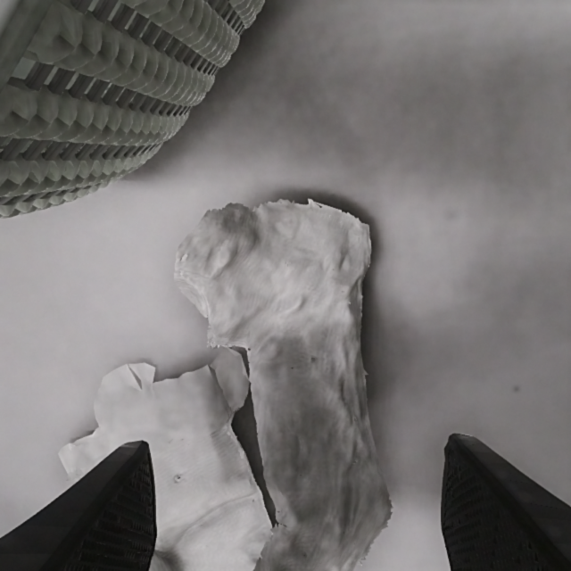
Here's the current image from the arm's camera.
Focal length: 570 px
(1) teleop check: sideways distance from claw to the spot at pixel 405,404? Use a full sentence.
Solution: The side-to-side move that centers the gripper on the spot at pixel 405,404 is 1.2 in right.
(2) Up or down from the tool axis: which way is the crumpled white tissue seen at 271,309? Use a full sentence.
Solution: For pointing at the crumpled white tissue seen at 271,309, the required vertical shift in the end effector's frame is up.
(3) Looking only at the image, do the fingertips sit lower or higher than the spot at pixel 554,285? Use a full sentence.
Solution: In the image, the fingertips appear lower than the spot at pixel 554,285.
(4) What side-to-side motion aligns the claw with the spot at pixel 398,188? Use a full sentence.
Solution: The horizontal offset in the image from the tool tip to the spot at pixel 398,188 is 1.0 in right.
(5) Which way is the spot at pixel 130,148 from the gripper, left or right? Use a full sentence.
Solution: To grasp the spot at pixel 130,148, the jaws have to slide left.
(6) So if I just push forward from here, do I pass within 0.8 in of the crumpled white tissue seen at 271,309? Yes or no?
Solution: No.
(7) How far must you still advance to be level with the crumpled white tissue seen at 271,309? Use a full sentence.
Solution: Projected onto the approach axis, the distance from the fingertips to the crumpled white tissue seen at 271,309 comes to 0.9 in.
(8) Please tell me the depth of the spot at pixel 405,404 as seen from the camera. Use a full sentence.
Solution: The camera is separated from the spot at pixel 405,404 by 6.1 in.
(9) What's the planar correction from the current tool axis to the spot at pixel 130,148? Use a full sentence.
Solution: Aligning the claw with the spot at pixel 130,148 in the gripper's own frame takes 1.4 in left and 2.7 in up.
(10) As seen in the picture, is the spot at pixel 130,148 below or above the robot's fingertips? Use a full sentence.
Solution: The spot at pixel 130,148 appears above the robot's fingertips in the picture.
